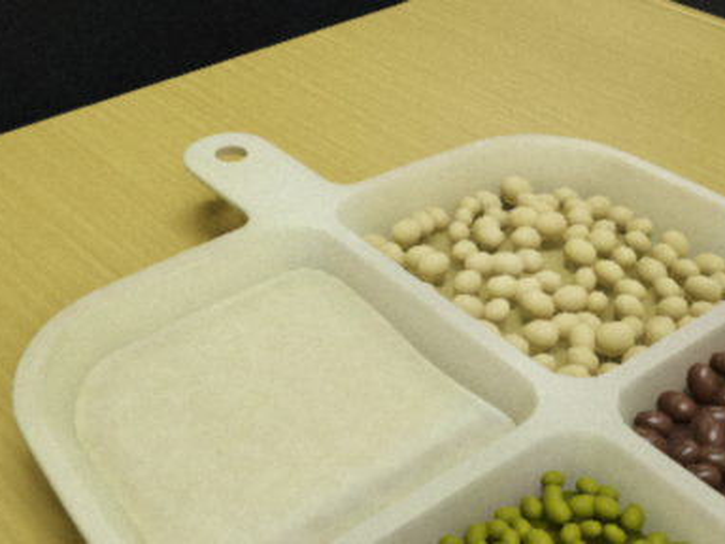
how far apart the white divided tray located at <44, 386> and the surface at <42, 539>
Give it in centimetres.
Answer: 2.6 cm
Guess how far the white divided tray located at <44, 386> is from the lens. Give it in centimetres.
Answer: 18.7 cm
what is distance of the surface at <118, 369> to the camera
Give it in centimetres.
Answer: 20.2 cm
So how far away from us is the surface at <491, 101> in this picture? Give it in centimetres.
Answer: 32.4 cm
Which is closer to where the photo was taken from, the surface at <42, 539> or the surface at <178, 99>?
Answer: the surface at <42, 539>
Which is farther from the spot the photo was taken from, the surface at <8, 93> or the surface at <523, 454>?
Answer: the surface at <8, 93>
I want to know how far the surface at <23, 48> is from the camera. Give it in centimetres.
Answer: 39.0 cm
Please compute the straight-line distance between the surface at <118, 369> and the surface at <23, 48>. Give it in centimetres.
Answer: 22.8 cm
